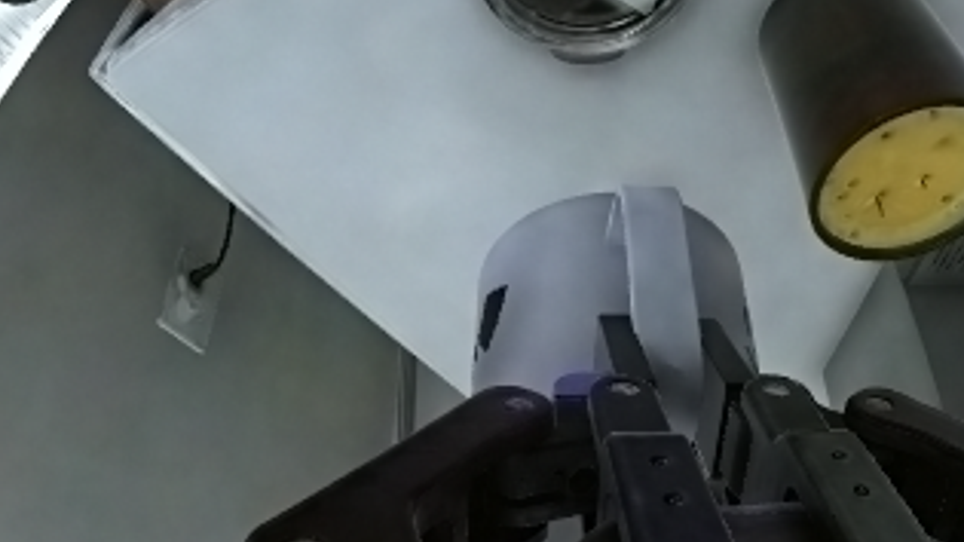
From the end effector fingertips to the dark cylindrical container near (895, 185) it is 6.3 inches.
